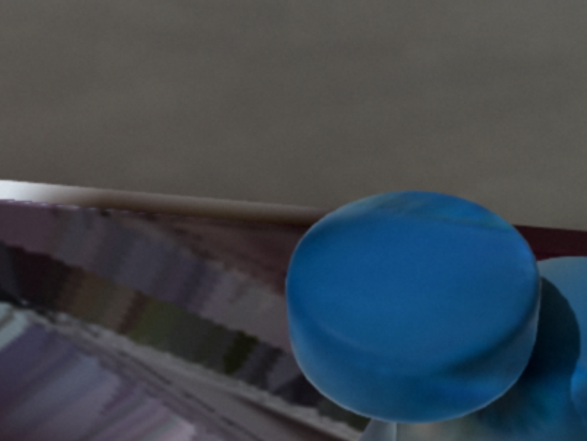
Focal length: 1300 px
Looking at this photo, would you say the surface at (448, 230) is nearer to the camera than the surface at (393, 116)? (Y/N)
Answer:
Y.
Answer this for the image: the surface at (410, 66) closer to the camera than the surface at (416, 381)? (Y/N)
Answer:
N.
Compute the depth of the surface at (485, 123) in camera coordinates. Report lengths in cm.
Answer:
26.6
